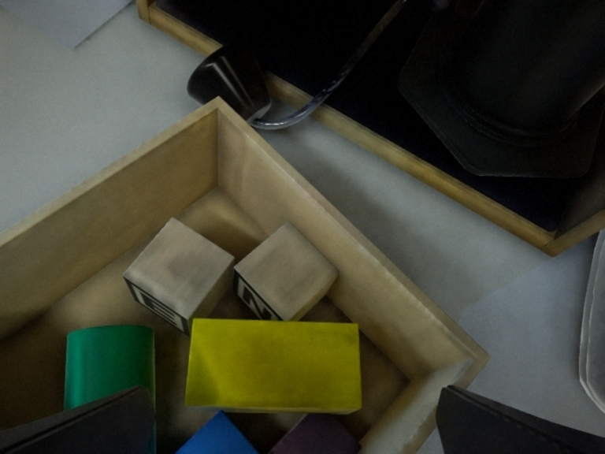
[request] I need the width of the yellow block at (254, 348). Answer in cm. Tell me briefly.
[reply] The yellow block at (254, 348): about 3.2 cm.
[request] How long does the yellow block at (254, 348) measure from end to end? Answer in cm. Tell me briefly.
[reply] About 5.9 cm.
